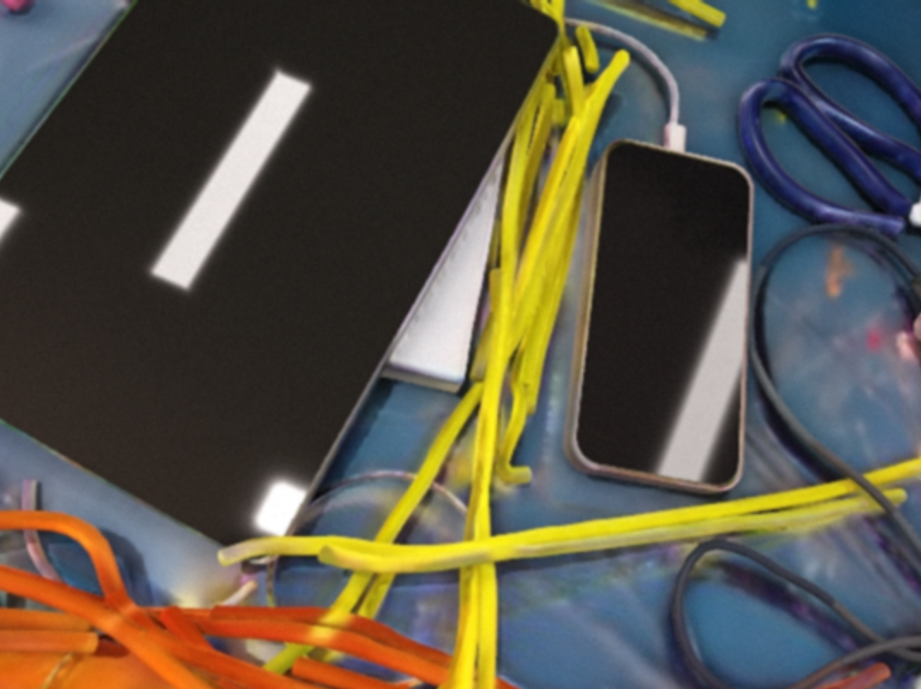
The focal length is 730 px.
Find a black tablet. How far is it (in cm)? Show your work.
Position in the image: (225, 367)
Endpoints: (58, 98), (422, 303)
Span in the image = sqrt((422 - 58)^2 + (303 - 98)^2) = 418 px
Real span ≈ 16.1 cm
Distance from the camera = focal length * real span / span in the image = 730 * 16.1 / 418 = 28.1 cm
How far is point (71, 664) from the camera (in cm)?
23.2
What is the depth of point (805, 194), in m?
0.339
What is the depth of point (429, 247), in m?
0.285
